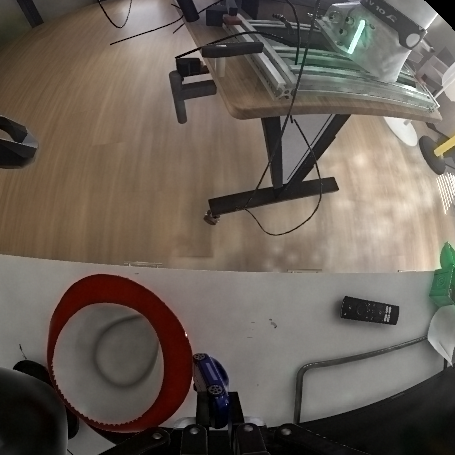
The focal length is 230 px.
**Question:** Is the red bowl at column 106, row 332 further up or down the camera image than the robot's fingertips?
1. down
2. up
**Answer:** 2

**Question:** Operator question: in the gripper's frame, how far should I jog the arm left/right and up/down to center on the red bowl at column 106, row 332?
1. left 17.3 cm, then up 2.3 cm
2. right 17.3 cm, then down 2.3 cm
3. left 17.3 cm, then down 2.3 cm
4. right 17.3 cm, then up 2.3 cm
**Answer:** 3

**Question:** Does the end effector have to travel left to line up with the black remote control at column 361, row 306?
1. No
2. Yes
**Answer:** 1

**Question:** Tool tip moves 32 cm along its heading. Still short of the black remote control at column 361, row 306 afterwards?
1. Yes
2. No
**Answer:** 2

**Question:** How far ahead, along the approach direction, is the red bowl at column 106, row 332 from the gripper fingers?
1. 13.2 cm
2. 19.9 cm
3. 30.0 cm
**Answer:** 2

